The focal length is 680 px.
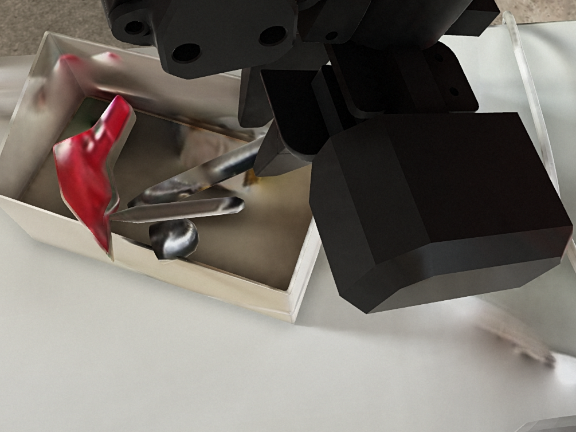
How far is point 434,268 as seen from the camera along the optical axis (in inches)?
5.84

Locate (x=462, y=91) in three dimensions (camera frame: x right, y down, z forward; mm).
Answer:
(50, -35, 194)

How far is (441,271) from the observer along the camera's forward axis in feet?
0.49

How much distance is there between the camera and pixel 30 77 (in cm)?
28.0

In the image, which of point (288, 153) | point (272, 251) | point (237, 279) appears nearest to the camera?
point (288, 153)

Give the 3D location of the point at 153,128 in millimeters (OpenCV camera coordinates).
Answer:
(-62, -40, 316)

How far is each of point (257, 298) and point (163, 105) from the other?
105 millimetres

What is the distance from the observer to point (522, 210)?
161mm

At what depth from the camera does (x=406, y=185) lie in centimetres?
15.1

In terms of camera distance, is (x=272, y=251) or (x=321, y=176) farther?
(x=272, y=251)

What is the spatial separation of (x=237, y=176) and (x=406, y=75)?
139mm

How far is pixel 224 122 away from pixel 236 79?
0.130 ft

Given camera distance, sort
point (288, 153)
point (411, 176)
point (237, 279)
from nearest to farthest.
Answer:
1. point (411, 176)
2. point (288, 153)
3. point (237, 279)

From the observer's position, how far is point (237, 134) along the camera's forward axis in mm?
323

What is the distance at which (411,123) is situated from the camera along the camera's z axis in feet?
0.53

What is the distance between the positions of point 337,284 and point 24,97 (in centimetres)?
17.8

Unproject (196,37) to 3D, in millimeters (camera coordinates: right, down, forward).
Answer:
(-18, -35, 134)

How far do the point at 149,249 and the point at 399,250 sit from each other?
0.442ft

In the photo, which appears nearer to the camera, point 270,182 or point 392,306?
point 392,306

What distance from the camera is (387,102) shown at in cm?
18.3

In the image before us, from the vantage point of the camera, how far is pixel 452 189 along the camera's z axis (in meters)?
0.16

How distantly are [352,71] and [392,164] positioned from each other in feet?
0.13
